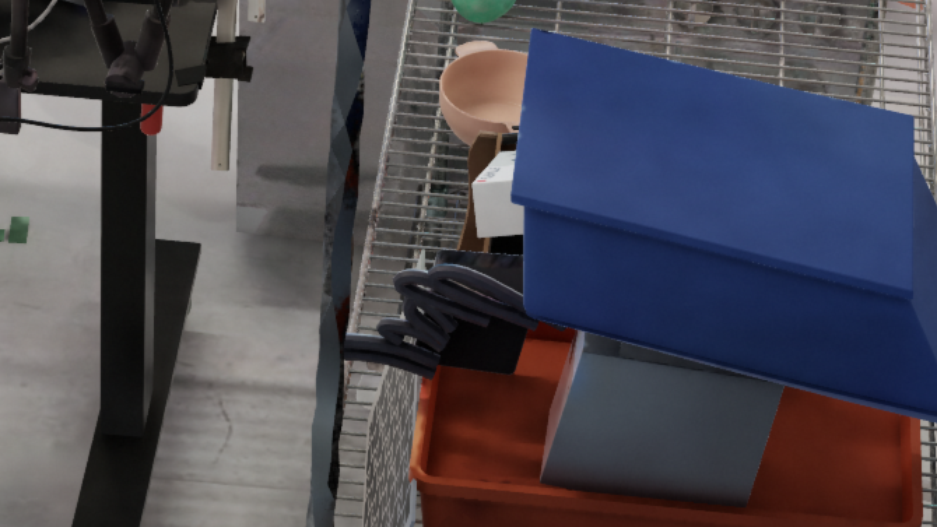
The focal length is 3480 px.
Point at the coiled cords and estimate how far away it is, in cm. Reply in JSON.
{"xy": [435, 337], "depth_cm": 271.1}
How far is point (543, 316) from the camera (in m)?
2.572
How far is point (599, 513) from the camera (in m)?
2.693
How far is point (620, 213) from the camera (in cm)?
251.2
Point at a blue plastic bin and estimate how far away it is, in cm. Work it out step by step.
Location: (827, 274)
Edge pixels: (713, 366), (778, 85)
Apparent span = sqrt((778 - 713)**2 + (366 - 85)**2) = 288 px
True span ~ 22.0 cm
Depth = focal length * true span / apparent span = 3480 * 22.0 / 288 = 265.8 cm
